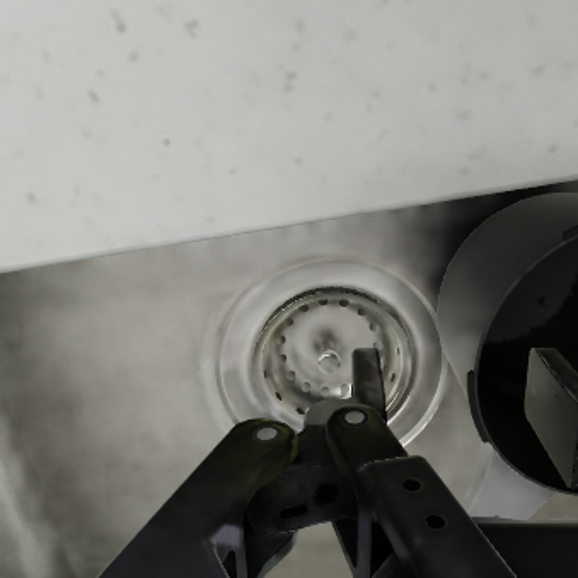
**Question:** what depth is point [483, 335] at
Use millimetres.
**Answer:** about 201 millimetres

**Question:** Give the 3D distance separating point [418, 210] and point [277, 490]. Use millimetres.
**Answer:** about 180 millimetres

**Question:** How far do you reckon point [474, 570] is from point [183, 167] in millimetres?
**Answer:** about 84 millimetres

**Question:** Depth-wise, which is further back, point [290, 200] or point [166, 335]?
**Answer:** point [166, 335]

